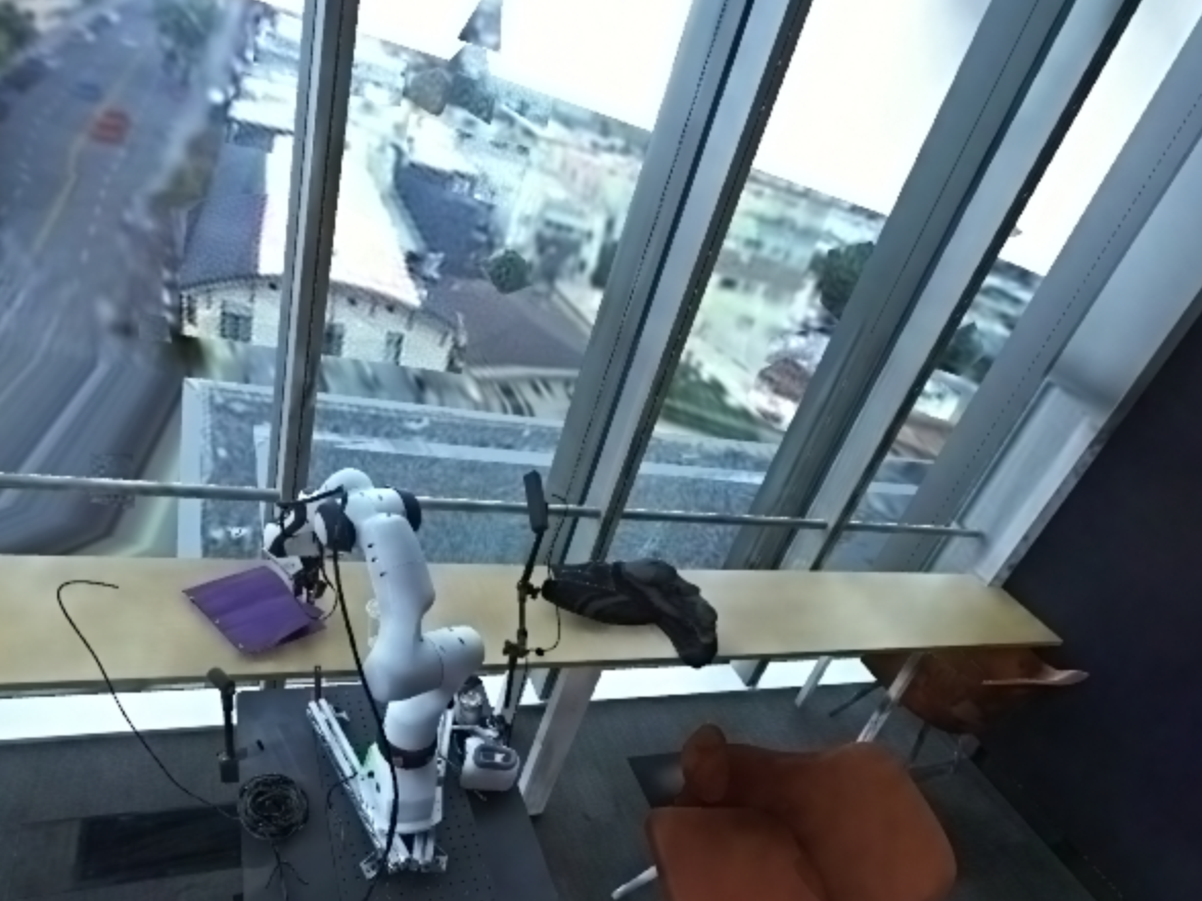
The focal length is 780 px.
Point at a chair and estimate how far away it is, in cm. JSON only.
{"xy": [847, 869], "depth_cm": 219.6}
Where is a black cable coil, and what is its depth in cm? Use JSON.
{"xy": [293, 818], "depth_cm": 158.8}
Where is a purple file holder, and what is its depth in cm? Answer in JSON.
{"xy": [274, 618], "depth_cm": 205.4}
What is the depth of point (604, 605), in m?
2.435
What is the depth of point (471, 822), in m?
1.723
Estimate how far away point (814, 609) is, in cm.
291.8
